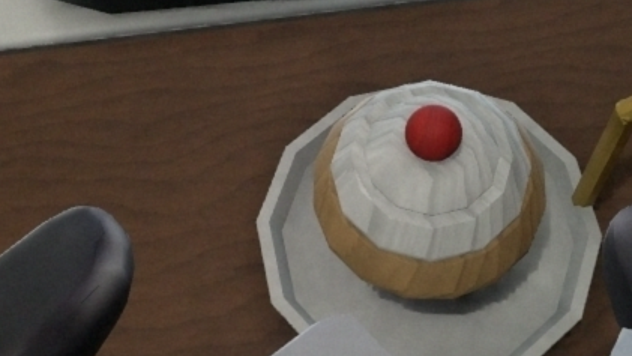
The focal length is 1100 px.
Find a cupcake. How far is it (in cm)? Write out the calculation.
Location: (398, 153)
Opposite edges: (322, 146), (535, 234)
Apparent size = sqrt((535 - 322)^2 + (234 - 146)^2) = 230 px
True size ≈ 4.7 cm
Depth = focal length * true size / apparent size = 1100 * 4.7 / 230 = 22.5 cm
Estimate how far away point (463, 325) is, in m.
0.244
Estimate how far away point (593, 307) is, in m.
0.248
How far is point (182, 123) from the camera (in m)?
0.273
